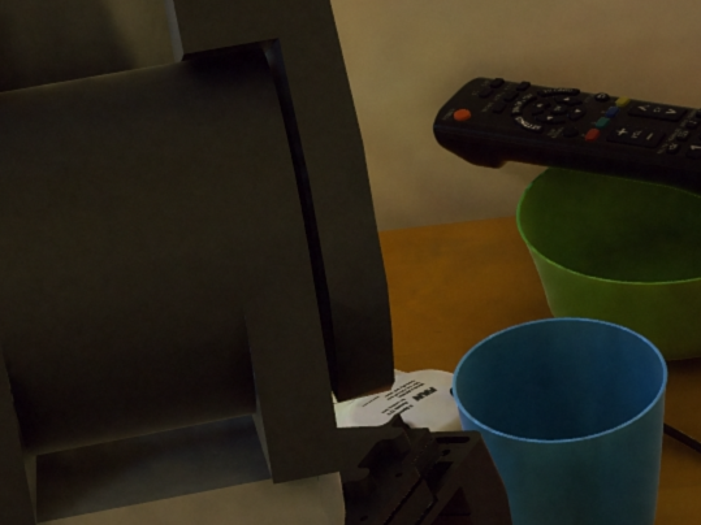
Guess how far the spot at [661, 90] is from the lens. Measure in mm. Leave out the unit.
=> 1146
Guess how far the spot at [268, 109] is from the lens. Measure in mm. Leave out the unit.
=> 409
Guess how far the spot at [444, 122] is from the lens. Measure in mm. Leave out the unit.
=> 1083
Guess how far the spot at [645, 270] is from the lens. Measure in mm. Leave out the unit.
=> 1092
